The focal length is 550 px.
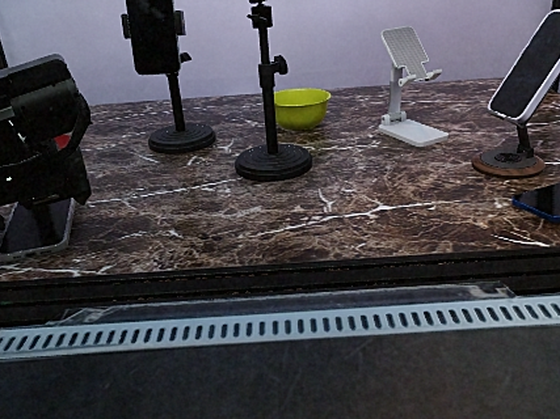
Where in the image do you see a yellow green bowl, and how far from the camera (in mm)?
(304, 114), 927 mm

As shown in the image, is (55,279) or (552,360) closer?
(552,360)

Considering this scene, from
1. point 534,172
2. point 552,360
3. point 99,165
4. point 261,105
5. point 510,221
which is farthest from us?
point 261,105

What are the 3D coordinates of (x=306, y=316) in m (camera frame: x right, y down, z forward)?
(0.023, 0.094, 0.484)

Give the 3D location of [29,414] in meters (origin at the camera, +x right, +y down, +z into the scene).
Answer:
(-0.183, 0.150, 0.405)

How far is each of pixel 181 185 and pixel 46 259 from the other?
222 millimetres

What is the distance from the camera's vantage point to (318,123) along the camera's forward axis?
95.9 cm

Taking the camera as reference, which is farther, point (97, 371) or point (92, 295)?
point (92, 295)

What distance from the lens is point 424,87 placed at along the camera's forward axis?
45.72 inches

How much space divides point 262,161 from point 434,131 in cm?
29.4

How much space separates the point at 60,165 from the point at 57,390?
262 mm

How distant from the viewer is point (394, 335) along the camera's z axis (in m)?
0.454

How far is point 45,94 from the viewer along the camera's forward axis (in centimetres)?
50.5

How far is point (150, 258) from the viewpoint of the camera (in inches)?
23.69

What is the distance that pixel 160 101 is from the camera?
119.8cm

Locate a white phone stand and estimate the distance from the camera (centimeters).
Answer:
[408,56], 85.1 centimeters

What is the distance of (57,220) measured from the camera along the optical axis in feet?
2.221

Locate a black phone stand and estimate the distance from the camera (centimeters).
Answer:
(278, 157), 78.9 centimeters

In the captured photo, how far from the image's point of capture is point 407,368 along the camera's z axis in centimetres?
41.9

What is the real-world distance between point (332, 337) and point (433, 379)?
3.47 inches
